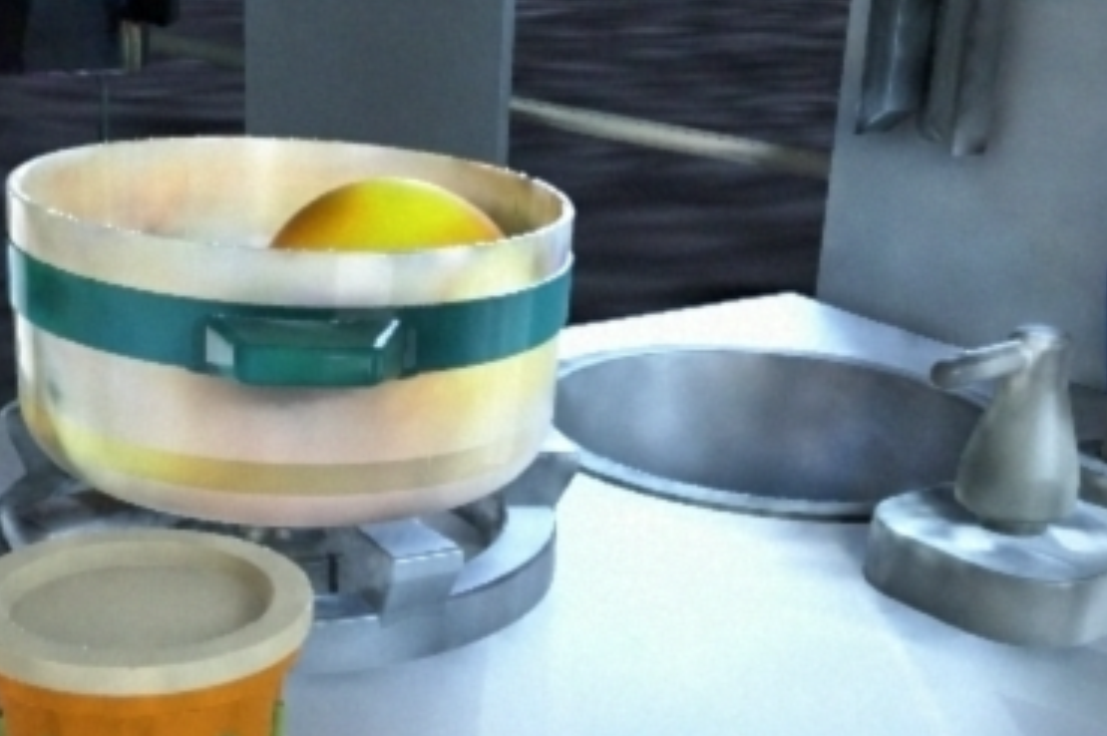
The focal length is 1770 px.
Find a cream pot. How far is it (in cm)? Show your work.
Pixel: (429, 372)
Edge pixels: (15, 332), (561, 332)
Size in the image = 561 - 15 = 546 px
Real size ~ 11.3 cm
Depth = focal length * real size / size in the image = 1770 * 11.3 / 546 = 36.6 cm
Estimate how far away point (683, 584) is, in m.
0.421
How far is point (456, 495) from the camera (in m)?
0.371
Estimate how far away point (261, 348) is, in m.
0.321
